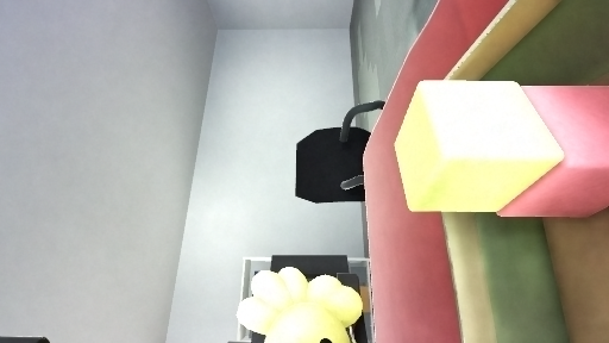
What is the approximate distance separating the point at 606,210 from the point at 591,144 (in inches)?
2.57

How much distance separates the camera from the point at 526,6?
0.161m

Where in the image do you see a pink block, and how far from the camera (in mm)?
(579, 180), 146 mm

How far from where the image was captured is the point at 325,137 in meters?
1.694

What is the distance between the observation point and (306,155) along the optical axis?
1.707 metres

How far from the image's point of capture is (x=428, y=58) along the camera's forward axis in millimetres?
445

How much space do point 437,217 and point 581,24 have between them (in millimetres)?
299

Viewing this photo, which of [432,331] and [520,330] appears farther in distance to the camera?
[432,331]

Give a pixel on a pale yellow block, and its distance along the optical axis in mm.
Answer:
[470,130], 144 mm

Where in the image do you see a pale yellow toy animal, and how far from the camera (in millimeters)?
[278, 310], 176 millimeters

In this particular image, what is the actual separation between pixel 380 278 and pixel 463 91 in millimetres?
679

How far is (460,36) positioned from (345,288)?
343 mm

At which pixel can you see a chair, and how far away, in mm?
[334, 168], 1615 mm

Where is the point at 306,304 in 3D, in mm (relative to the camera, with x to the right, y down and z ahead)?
(1, 84, 174)

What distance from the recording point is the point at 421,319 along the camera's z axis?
0.469m

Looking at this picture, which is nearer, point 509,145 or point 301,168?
point 509,145

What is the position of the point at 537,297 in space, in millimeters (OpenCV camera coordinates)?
(175, 94, 208)

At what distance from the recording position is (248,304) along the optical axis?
0.176 meters

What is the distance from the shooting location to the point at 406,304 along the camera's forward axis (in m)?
0.543

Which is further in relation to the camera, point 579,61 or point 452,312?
point 452,312

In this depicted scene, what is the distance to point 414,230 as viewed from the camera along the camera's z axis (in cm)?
50.2
